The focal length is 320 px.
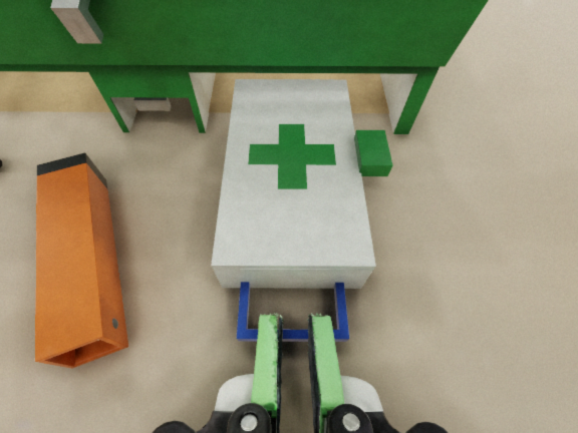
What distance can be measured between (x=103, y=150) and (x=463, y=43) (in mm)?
290

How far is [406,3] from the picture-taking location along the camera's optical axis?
13.0 centimetres

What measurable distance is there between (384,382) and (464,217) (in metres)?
0.100

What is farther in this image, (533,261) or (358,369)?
(533,261)

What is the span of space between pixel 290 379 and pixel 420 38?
163mm

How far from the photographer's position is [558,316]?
0.494 feet

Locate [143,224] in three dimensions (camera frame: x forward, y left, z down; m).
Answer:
(0.172, 0.080, 0.004)

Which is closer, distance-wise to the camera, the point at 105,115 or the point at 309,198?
the point at 309,198

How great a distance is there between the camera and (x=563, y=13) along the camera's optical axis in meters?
0.295

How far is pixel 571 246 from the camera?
0.170 metres

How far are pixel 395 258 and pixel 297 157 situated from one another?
0.072m

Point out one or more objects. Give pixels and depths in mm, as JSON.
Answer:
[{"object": "white box", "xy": [305, 227], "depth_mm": 140}, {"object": "sheath", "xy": [67, 316], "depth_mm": 122}]

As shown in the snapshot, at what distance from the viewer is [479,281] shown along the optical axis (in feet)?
0.521

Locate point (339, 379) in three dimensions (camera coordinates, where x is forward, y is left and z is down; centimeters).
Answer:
(10.1, -1.6, 5.2)

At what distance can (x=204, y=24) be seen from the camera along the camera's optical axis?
138 millimetres

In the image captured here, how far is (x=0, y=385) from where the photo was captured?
0.131m

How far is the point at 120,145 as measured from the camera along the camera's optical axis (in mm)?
201
